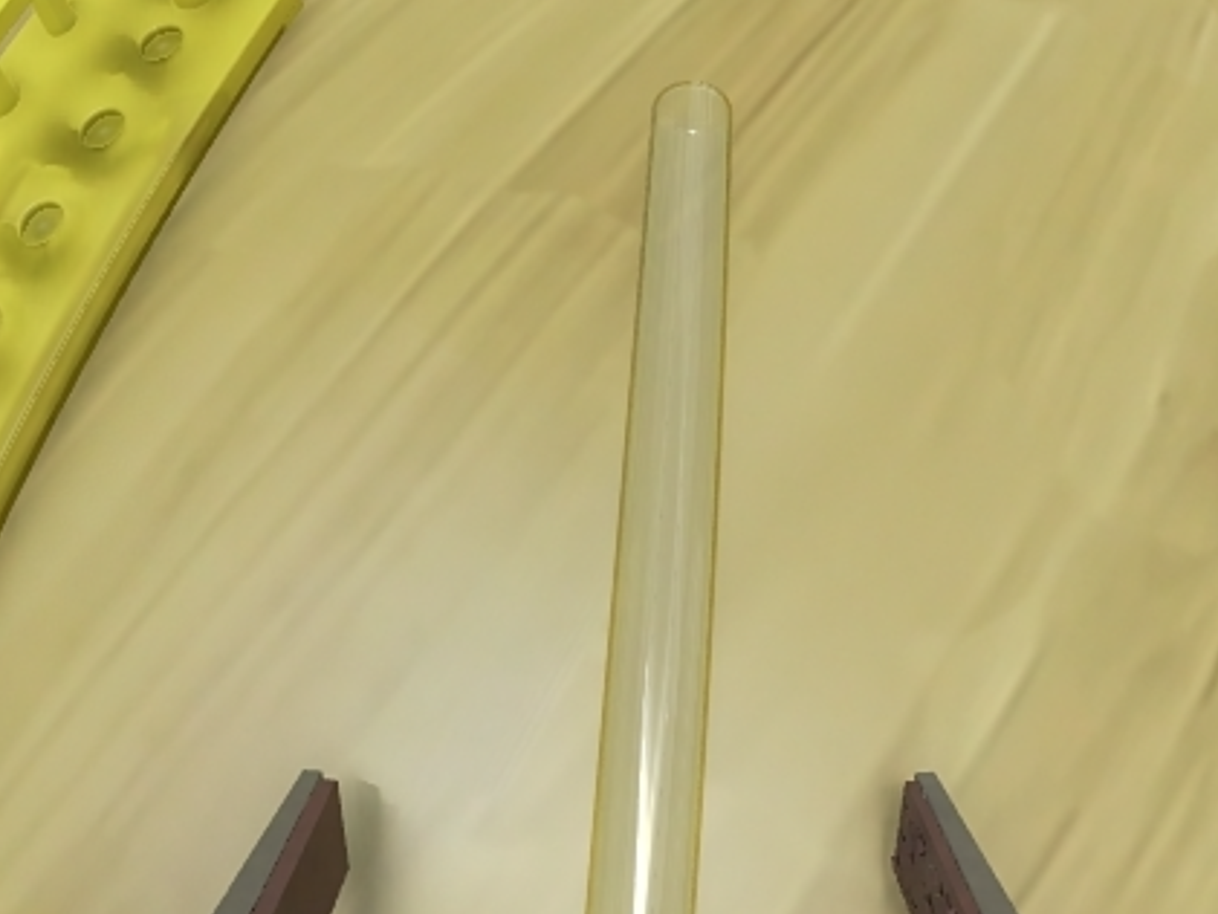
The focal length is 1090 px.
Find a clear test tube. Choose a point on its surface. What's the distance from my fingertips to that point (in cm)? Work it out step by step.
Where the fingertips would meet: at (617, 835), depth: about 16.7 cm
Clear test tube: at (669, 591), depth: about 19.1 cm
Ahead = object depth - fingertip depth = 19.1 - 16.7 = 2.4 cm
Right of the fingertips: about 0.9 cm
Down from the fingertips: about -3.7 cm
Total distance = sqrt(ahead^2 + right^2 + down^2) = sqrt(2.4^2 + 0.9^2 + (-3.7)^2) = 4.5 cm
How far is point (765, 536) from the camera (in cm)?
21.5
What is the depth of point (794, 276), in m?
0.245
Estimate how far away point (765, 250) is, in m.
0.249
